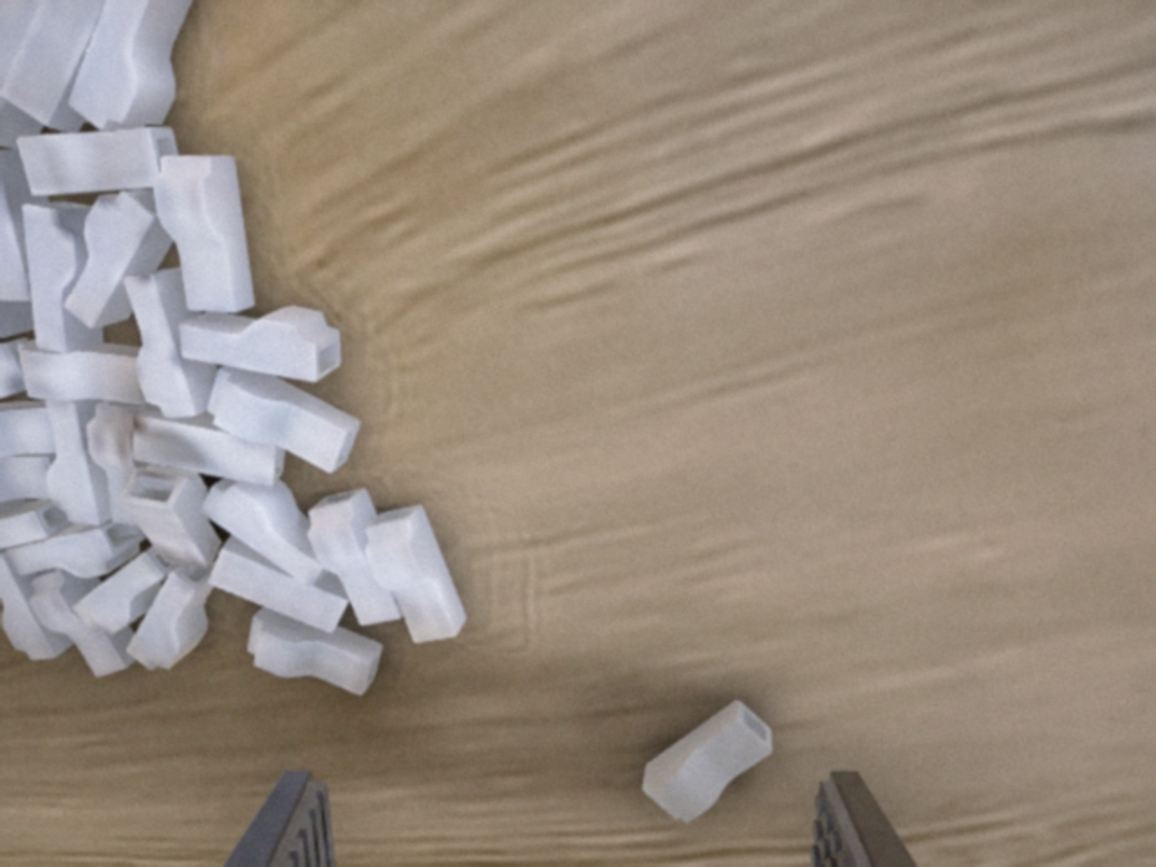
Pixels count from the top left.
viewer distance to the white connector at (730, 754): 15.5 cm.
the white connector at (730, 754) estimated length: 2.7 cm.
